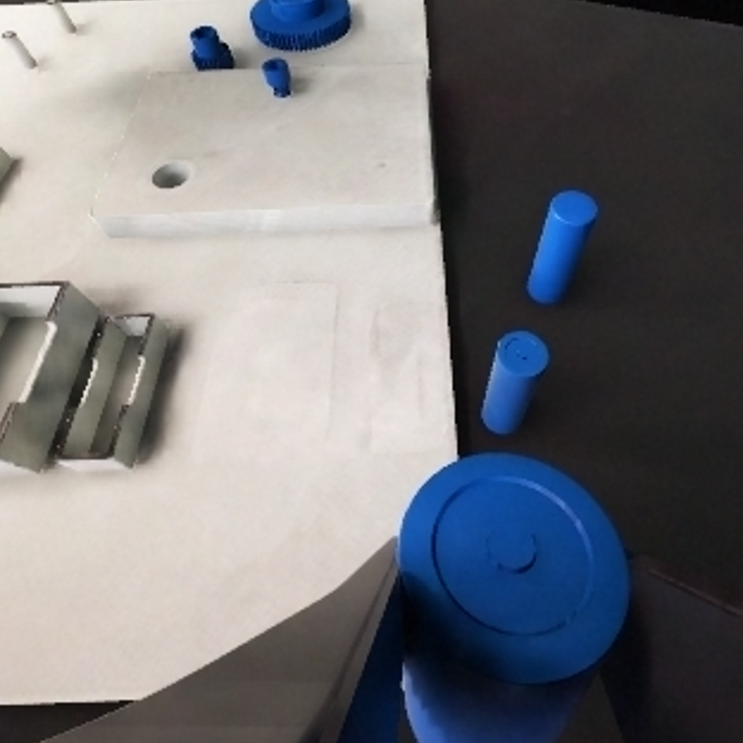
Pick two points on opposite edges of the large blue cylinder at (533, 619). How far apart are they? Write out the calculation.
Real span ≈ 3.1 cm
Edge pixels: (402, 625), (628, 615)
Apparent span = √((628 - 402)² + (625 - 615)²) = 226 px
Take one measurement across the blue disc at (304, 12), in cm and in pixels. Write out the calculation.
Real span ≈ 6.1 cm
Edge pixels: (252, 26), (347, 2)
Apparent span = √((347 - 252)² + (26 - 2)²) = 98 px
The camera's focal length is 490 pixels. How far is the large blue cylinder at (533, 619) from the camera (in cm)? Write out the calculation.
Depth = focal length · real span / apparent span = 490 · 3.1 / 226 = 6.7 cm
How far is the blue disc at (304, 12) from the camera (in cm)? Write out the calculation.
Depth = focal length · real span / apparent span = 490 · 6.1 / 98 = 30.5 cm
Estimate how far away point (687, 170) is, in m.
0.244
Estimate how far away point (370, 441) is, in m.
0.168
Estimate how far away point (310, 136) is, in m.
0.233
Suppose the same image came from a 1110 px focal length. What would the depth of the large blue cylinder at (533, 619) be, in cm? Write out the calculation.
Depth = focal length · real span / apparent span = 1110 · 3.1 / 226 = 15.2 cm
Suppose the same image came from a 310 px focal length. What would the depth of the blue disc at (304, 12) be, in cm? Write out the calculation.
Depth = focal length · real span / apparent span = 310 · 6.1 / 98 = 19.3 cm
